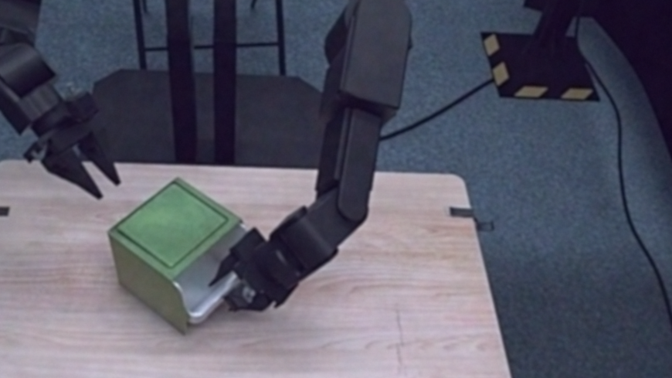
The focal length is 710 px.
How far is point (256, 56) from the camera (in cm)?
238.1
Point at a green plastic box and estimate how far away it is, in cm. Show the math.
Position in the image: (179, 221)
Endpoints: (136, 298), (204, 194)
Size in pixels = √((204 - 136)² + (298 - 194)²) = 124 px
Real size ≈ 18.2 cm
Depth = focal length · real size / size in pixels = 710 · 18.2 / 124 = 104.2 cm
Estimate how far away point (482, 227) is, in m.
1.231
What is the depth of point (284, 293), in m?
0.953
